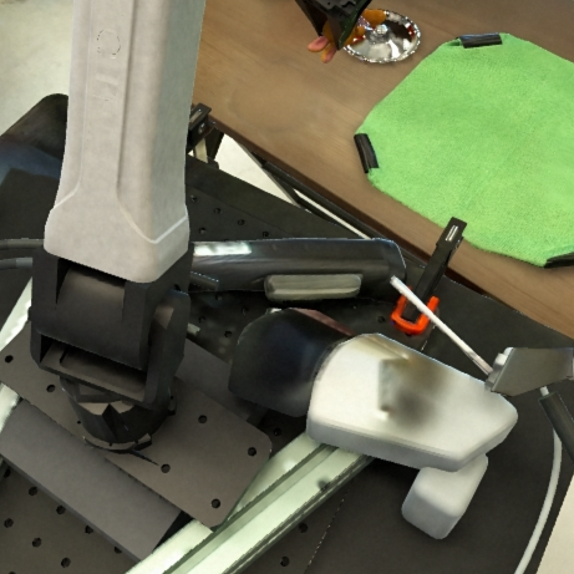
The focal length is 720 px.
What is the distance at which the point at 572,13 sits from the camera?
883 millimetres

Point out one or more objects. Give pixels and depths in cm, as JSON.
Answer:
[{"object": "black elongated gadget", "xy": [308, 277], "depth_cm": 56.2}, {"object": "white cable", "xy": [528, 554], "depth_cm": 46.5}, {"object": "white rounded gadget", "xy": [366, 400], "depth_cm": 46.8}, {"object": "green cloth", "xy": [453, 130], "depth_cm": 76.9}]

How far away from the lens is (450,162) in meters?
0.744

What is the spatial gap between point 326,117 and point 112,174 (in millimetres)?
474

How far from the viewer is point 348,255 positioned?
56.3 centimetres

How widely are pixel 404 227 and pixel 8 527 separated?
43.2 cm

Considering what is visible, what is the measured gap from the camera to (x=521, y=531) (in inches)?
20.53

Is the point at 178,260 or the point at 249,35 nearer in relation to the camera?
the point at 178,260

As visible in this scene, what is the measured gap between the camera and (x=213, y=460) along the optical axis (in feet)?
1.538

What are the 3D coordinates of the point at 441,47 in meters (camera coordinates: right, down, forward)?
(0.181, -0.280, 0.834)

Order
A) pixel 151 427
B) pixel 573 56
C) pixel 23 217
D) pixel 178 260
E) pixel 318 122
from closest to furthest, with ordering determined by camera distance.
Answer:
pixel 178 260
pixel 151 427
pixel 23 217
pixel 318 122
pixel 573 56

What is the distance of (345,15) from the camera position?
2.141 ft

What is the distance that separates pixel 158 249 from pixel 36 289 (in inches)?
2.90

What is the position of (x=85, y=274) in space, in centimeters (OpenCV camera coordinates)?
(-10.8, -0.7, 38.3)

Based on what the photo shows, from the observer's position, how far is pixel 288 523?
0.477 m

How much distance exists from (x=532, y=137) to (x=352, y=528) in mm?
466

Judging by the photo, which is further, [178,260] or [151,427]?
[151,427]

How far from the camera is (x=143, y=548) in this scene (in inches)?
17.98
